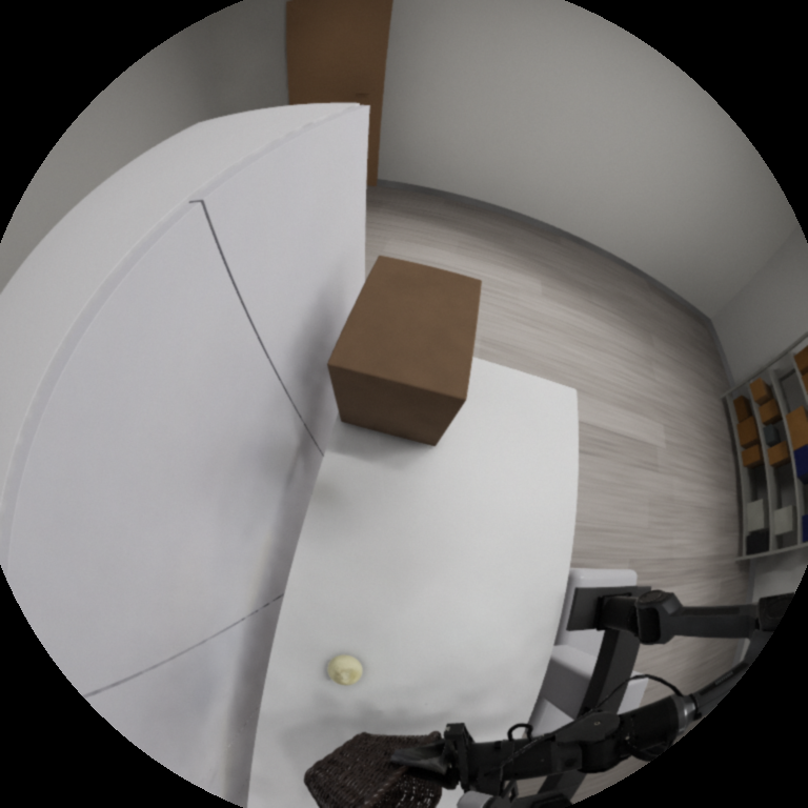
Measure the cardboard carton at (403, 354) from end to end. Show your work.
Physical span ≈ 32.9 cm
Edge pixels: (383, 433), (427, 265)
Span in the image = √((427 - 383)² + (433 - 265)²) = 174 px
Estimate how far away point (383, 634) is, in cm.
43.5
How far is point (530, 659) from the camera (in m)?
0.42
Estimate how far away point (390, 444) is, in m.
0.59
